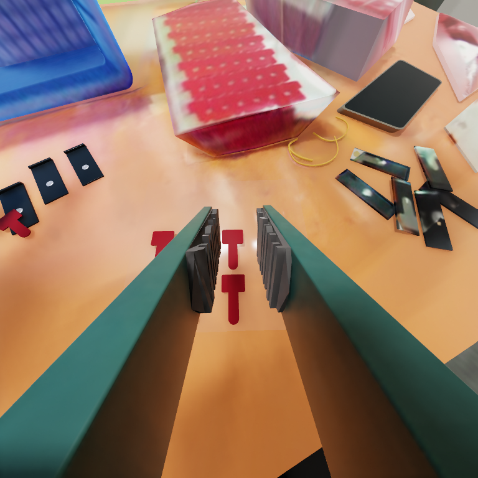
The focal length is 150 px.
[request] Which way to the dark phone from the tool tip, left or right?
[reply] right
[request] Which way to the glossy black plate at [405, 205] from the tool tip, left or right?
[reply] right
[request] Which way to point [73, 30] from the tool tip, left or right?
[reply] left
[request] Which way to point [368, 203] from the tool tip, left or right?
[reply] right
[request] Along the tool's pointing axis, how far past the tip is the glossy black plate at [405, 205]? (in mm) Digits only.
[reply] 67
[request] in my own camera frame should I move up or down so I'm pointing straight at the dark phone
[reply] up
[request] Q: fingertip offset to point [228, 247] in gripper frame? (in mm)
[reply] left by 8, down by 33 and forward by 35
[request] What is the depth gap between the gripper fingertips and the dark phone, along the approach direction only? (in mm) Digits only.
[reply] 185
